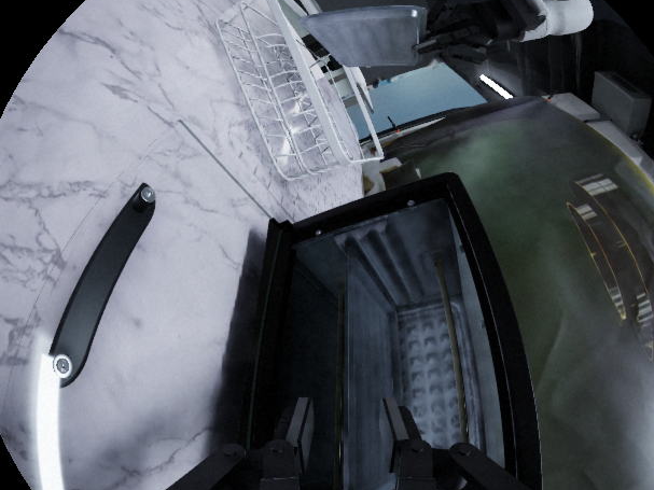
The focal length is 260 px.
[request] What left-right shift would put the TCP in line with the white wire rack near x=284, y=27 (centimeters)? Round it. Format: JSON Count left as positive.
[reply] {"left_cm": 7}
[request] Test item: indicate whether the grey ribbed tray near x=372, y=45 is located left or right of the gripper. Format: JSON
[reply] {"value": "right"}
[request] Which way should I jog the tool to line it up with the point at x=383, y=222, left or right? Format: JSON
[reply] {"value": "right"}
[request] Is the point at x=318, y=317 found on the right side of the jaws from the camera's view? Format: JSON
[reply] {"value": false}
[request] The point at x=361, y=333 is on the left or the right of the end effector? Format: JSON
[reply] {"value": "right"}
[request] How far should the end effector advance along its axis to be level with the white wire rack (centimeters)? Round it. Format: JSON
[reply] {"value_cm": 10}
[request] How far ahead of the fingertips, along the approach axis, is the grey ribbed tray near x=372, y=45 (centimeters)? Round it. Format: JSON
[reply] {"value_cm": 20}
